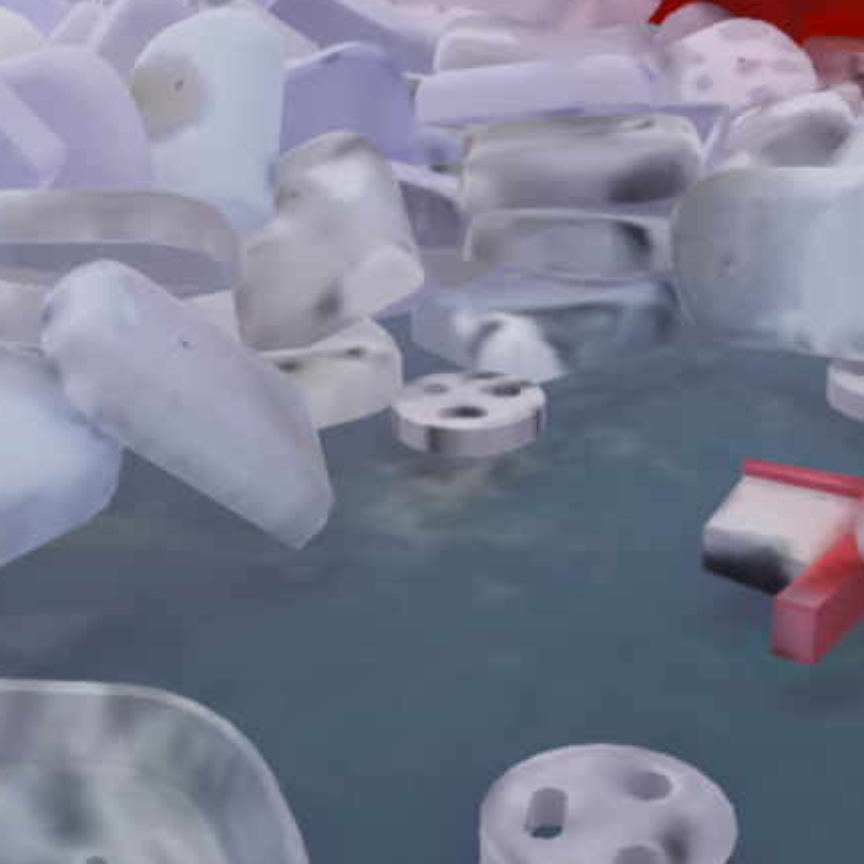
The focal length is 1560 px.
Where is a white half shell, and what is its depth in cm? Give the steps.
Pixel: (828, 280)
Endpoints: (785, 167), (785, 351)
Apparent size = 351 - 167 = 184 px
Physical size ≈ 2.2 cm
Distance = focal length · physical size / apparent size = 1560 · 2.2 / 184 = 18.7 cm
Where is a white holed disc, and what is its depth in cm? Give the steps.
Pixel: (654, 818)
Endpoints: (480, 841), (736, 841)
Apparent size = 736 - 480 = 256 px
Physical size ≈ 1.7 cm
Distance = focal length · physical size / apparent size = 1560 · 1.7 / 256 = 10.4 cm
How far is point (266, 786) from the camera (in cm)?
10.5
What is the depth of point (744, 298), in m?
0.19
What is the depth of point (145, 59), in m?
0.20
